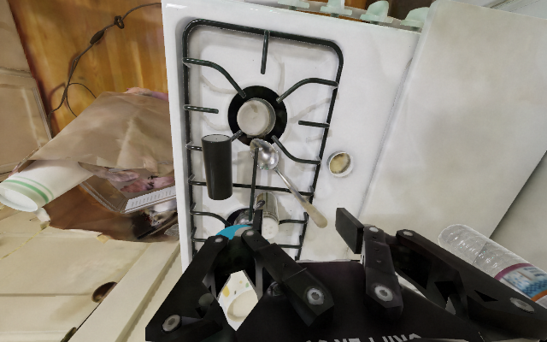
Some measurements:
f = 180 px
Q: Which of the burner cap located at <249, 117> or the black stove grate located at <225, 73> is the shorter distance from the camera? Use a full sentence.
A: Of the burner cap located at <249, 117> and the black stove grate located at <225, 73>, nearest the camera position is the black stove grate.
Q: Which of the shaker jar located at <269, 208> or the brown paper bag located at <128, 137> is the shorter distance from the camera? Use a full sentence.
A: Of the shaker jar located at <269, 208> and the brown paper bag located at <128, 137>, nearest the camera position is the shaker jar.
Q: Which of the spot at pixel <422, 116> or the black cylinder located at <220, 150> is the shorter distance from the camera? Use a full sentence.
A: Of the spot at pixel <422, 116> and the black cylinder located at <220, 150>, nearest the camera position is the black cylinder located at <220, 150>.
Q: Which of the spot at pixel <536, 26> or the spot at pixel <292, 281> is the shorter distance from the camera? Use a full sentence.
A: Of the spot at pixel <536, 26> and the spot at pixel <292, 281>, nearest the camera position is the spot at pixel <292, 281>.
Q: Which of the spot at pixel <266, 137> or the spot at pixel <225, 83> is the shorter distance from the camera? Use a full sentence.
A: Of the spot at pixel <266, 137> and the spot at pixel <225, 83>, nearest the camera position is the spot at pixel <225, 83>.
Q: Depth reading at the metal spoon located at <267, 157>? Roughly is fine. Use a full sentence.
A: The depth at the metal spoon located at <267, 157> is 32 cm.
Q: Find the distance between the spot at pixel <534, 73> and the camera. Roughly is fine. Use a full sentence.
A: The camera is separated from the spot at pixel <534, 73> by 26 cm.
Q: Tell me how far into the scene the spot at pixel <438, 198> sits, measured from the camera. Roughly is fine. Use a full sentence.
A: The depth of the spot at pixel <438, 198> is 33 cm.
